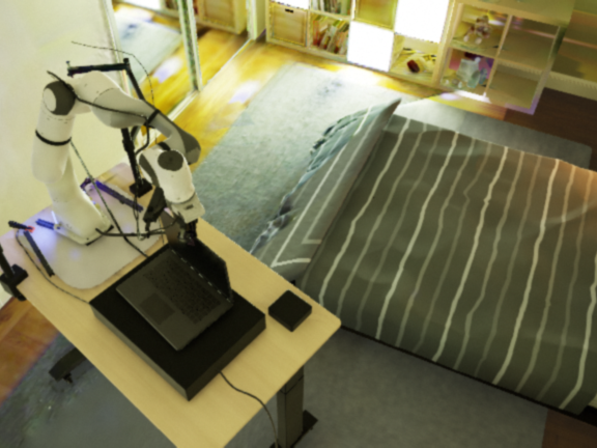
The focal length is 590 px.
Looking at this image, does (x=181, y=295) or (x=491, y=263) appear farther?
(x=491, y=263)

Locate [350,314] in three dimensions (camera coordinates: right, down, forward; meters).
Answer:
(0.252, 0.436, 2.845)

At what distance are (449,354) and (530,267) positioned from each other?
0.616 m

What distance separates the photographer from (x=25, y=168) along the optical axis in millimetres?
3036

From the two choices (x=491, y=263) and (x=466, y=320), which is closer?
(x=466, y=320)

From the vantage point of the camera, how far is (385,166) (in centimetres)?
337.9

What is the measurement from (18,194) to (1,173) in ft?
0.571

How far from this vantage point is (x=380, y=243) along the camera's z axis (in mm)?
2991

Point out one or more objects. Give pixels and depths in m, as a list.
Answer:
- laptop [196, 300]: 1.977 m

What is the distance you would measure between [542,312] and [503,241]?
0.441 m

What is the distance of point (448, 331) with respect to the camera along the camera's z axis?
8.759 feet

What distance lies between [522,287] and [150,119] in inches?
76.73

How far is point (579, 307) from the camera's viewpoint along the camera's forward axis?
2.758 metres

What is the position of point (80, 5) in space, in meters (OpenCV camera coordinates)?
(-1.098, -1.099, 3.019)

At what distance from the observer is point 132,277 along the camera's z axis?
6.709 ft

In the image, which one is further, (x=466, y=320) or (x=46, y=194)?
(x=46, y=194)

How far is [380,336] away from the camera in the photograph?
286.5 cm

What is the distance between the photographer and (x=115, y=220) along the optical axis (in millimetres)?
2262
